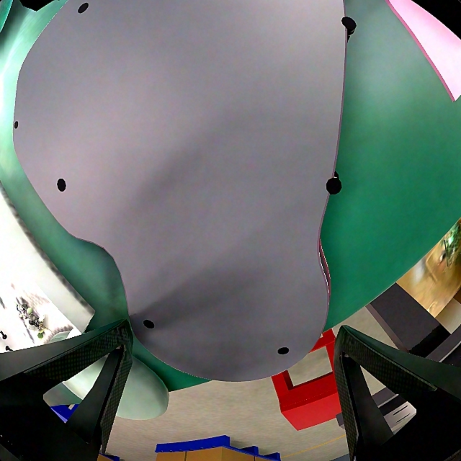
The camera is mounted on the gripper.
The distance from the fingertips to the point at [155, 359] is 5.1 cm.
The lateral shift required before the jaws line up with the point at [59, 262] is 8.6 cm to the left.
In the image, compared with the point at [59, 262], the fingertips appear lower.
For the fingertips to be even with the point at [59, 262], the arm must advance 0.5 cm.
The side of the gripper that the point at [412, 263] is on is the right.
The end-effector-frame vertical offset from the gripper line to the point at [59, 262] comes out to 3.1 cm up.
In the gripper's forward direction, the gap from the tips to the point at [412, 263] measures 1.1 cm.
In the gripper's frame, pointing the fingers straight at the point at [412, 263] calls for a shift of 9.2 cm to the right and 3.1 cm up.
